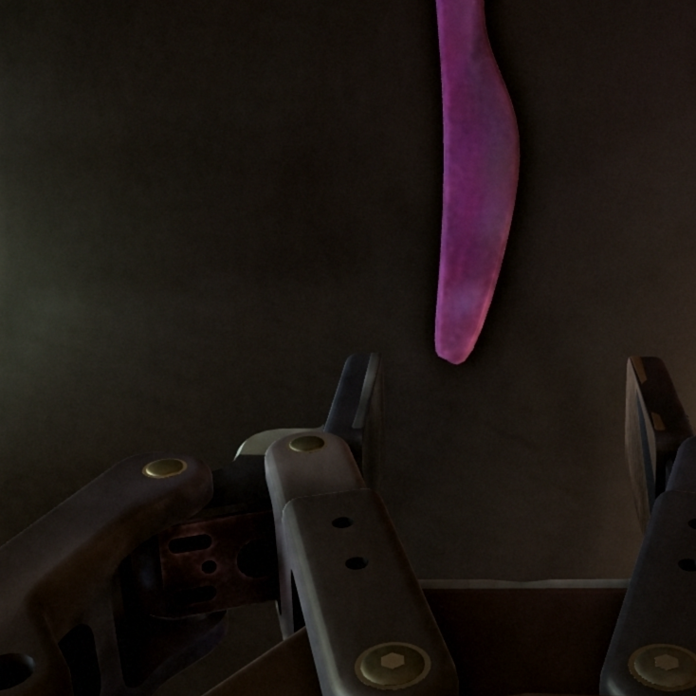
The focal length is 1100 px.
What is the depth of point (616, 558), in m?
0.308
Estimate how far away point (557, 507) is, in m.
0.305
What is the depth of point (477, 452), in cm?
30.2
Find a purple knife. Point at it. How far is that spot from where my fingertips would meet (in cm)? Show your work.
Where the fingertips would meet: at (506, 404), depth ≈ 20.2 cm
Purple knife: at (462, 301), depth ≈ 29.2 cm
Forward = object depth − fingertip depth = 29.2 − 20.2 = 9.0 cm
Right of the fingertips ≈ -1.0 cm
Down from the fingertips ≈ -2.4 cm
Straight-line distance = √(forward² + right² + down²) = √(9.0² + (-1.0)² + (-2.4)²) = 9.4 cm
